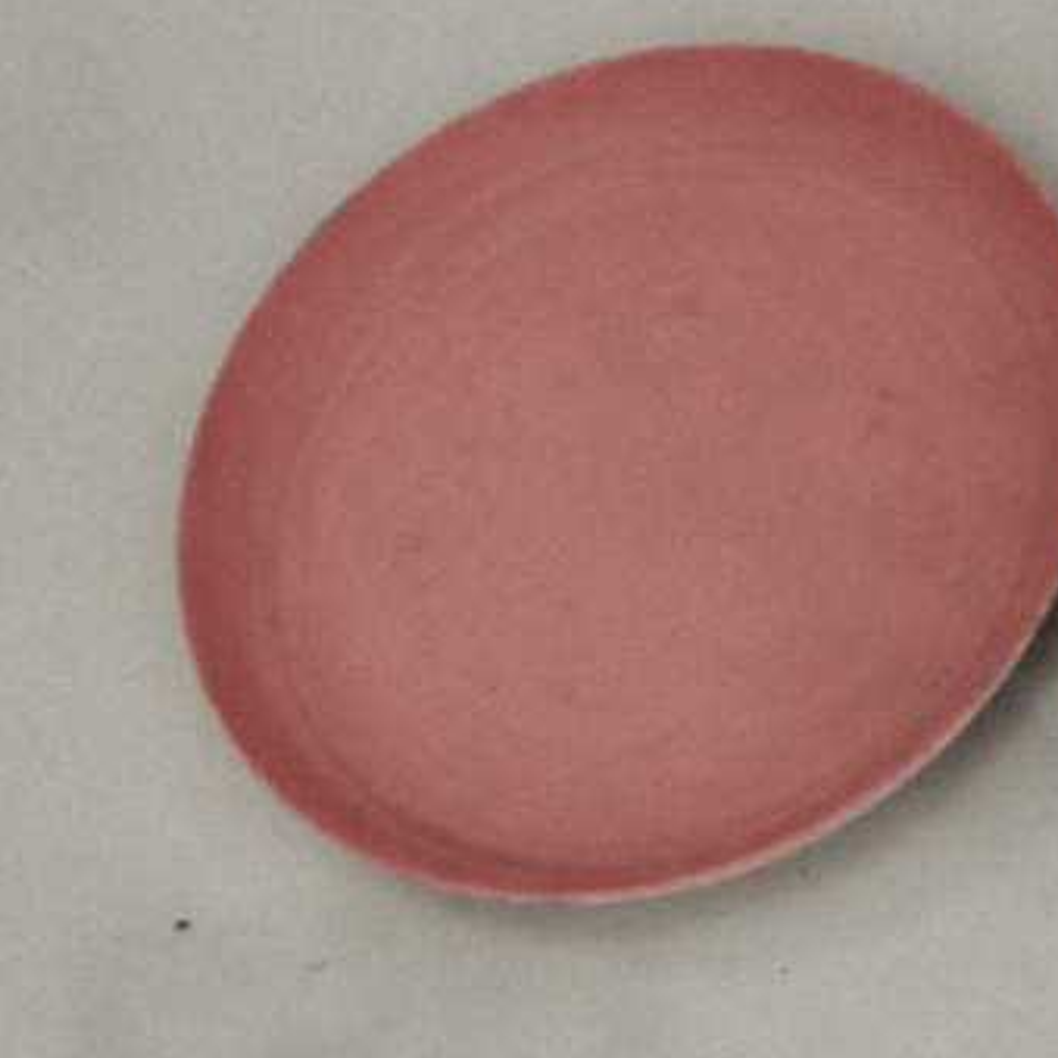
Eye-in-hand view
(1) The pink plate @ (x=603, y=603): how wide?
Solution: 0.202 m
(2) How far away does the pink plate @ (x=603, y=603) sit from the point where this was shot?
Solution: 0.413 m
